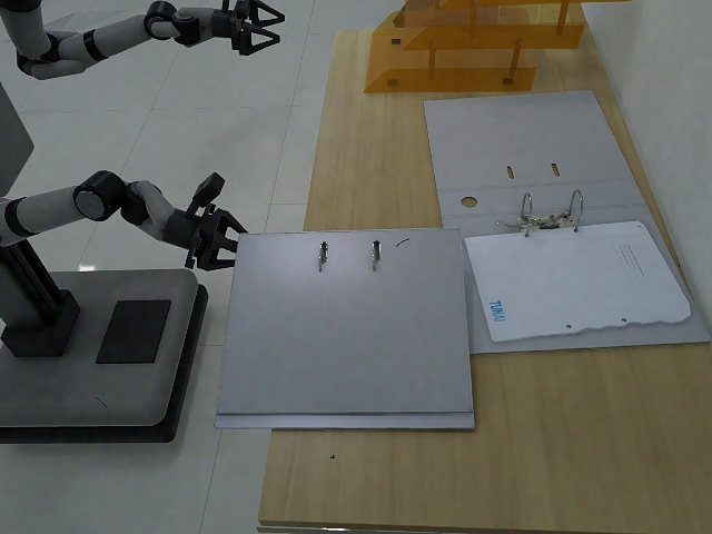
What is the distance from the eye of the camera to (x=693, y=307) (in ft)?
3.034

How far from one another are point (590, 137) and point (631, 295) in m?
0.390

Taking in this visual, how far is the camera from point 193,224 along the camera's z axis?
0.984 m

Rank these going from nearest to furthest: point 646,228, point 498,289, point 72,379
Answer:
point 498,289 → point 646,228 → point 72,379

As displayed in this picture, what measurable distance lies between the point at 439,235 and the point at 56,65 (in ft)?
3.118

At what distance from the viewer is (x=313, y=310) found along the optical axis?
91.4cm

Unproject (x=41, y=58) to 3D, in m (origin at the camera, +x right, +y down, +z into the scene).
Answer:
(-0.665, -0.442, 1.349)

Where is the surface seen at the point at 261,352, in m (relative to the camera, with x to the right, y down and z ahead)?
(-0.131, 0.119, 0.890)

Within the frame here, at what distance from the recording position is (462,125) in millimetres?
1258

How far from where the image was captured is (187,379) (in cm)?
167.9

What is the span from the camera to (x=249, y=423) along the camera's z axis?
2.773 feet

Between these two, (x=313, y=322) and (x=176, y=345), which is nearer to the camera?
(x=313, y=322)

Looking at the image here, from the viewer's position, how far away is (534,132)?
1.227 metres

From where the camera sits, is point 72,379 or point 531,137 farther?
point 72,379

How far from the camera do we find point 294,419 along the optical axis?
0.844 m

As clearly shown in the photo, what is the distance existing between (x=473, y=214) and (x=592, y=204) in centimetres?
20.3

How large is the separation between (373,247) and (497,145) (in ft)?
1.324
